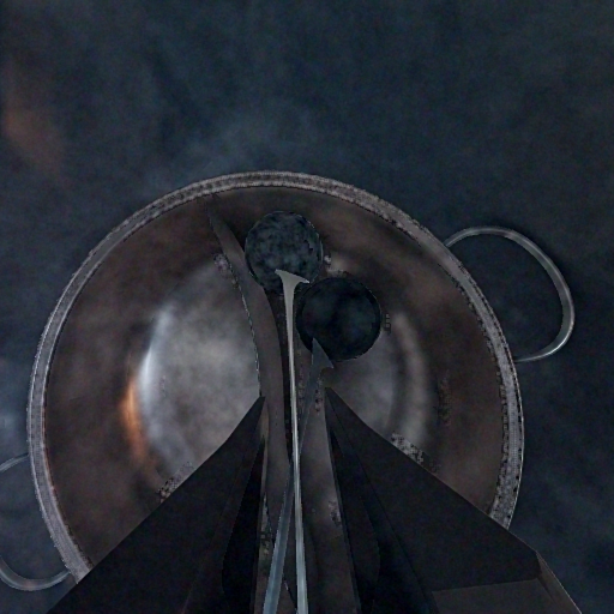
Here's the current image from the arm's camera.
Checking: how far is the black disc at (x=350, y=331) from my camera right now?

around 8.2in

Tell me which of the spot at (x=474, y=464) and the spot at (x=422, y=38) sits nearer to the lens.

the spot at (x=422, y=38)

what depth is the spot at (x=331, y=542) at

around 7.6in

